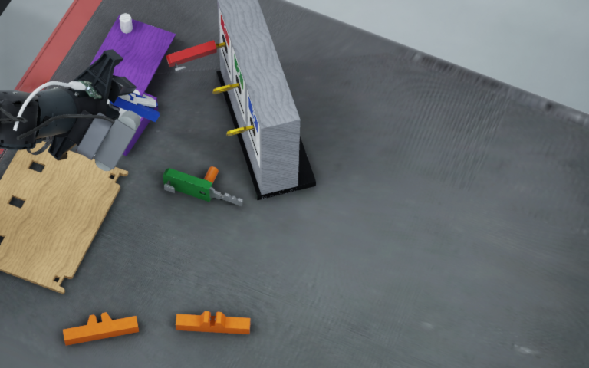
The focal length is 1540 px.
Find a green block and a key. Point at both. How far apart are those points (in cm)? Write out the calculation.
Green block: at (171, 175), depth ≈ 209.3 cm
Key: at (213, 193), depth ≈ 209.6 cm
Offset in the image plane ≈ 6.2 cm
Depth offset = 209.6 − 209.3 = 0.3 cm
Distance = √(offset in the image plane² + depth offset²) = √(6.2² + 0.3²) = 6.2 cm
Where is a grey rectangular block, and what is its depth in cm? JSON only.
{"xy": [268, 87], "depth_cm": 199.6}
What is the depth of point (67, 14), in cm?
227.8
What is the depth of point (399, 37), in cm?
323.6
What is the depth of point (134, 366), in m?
1.985
